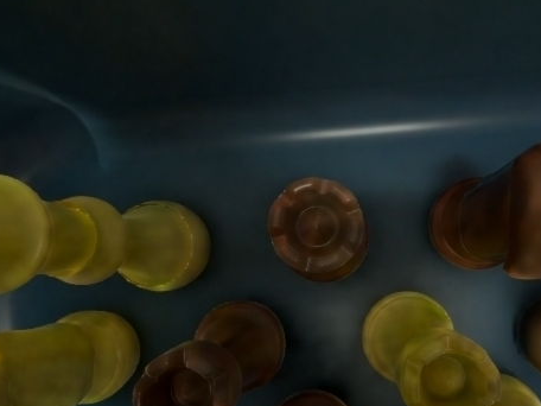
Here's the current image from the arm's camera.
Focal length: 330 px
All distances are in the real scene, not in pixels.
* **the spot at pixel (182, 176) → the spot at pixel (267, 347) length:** 5.7 centimeters.
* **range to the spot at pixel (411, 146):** 9.5 centimeters.
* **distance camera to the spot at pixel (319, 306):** 9.2 centimeters.
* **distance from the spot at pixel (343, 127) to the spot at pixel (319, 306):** 5.4 centimeters.
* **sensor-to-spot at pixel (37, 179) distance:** 11.7 centimeters.
